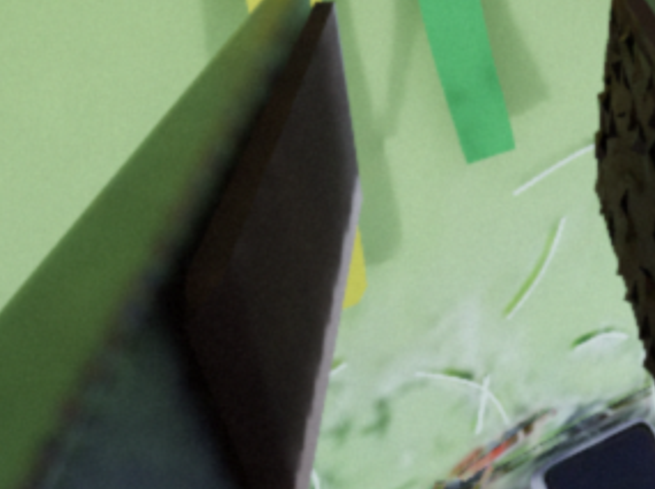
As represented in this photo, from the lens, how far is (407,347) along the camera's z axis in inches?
9.49

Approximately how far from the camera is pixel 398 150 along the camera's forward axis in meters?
0.18

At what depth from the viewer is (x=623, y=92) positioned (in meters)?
0.07

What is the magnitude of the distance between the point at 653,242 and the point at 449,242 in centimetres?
15.9

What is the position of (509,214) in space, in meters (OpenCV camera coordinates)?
(0.056, -0.009, 0.218)

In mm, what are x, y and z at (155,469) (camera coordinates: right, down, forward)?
(-8, 11, 38)

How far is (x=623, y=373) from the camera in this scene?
333mm

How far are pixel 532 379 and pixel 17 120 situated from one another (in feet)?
0.72

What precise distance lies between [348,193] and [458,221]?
0.14m

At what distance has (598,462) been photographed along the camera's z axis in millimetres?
351

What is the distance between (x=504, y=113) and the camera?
0.555ft

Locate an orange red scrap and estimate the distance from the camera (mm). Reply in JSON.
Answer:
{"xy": [488, 458], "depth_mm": 313}

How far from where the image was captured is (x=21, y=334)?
3.6 cm

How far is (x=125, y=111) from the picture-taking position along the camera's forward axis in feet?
0.49
